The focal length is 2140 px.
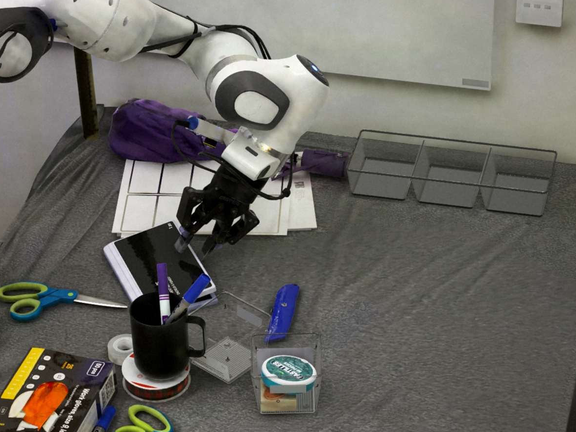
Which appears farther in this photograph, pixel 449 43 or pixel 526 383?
pixel 449 43

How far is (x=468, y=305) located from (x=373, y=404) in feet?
0.89

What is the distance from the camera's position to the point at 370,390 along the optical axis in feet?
10.16

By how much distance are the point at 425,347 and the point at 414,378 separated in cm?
7.4

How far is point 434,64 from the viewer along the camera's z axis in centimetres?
349.1

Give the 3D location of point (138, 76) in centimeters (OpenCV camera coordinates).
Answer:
(-25.7, -24.0, 368.2)

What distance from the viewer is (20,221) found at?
346.2 cm

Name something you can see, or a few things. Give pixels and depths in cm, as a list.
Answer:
- black mug [149, 348]: 304.0 cm
- clear container [295, 388]: 301.8 cm
- clear divided tray [450, 169]: 354.8 cm

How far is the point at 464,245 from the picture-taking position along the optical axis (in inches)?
133.04

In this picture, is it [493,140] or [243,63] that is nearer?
[243,63]

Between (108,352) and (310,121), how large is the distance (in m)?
0.46

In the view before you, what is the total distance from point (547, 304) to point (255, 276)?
1.485ft

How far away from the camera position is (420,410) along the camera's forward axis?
3059mm

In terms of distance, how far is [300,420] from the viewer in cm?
304.7

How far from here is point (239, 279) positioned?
3319 mm

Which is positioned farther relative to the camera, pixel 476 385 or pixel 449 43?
pixel 449 43

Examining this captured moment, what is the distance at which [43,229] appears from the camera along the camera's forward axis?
3425mm

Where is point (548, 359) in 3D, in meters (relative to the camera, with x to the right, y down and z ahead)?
(0.383, 0.210, 3.146)
